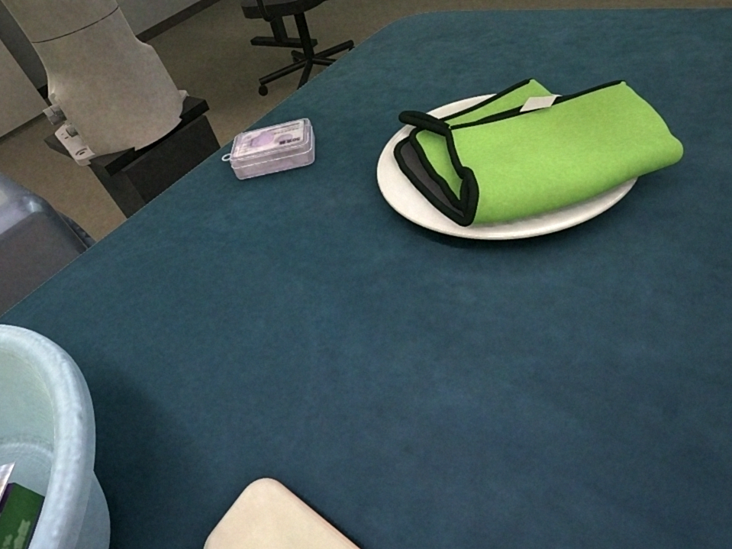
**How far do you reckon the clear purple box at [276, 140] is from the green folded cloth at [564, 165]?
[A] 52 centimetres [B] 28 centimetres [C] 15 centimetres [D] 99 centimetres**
B

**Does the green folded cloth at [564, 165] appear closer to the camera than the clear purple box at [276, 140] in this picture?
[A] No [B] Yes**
B

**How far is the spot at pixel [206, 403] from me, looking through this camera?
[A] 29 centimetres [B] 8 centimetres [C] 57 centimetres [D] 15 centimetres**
A

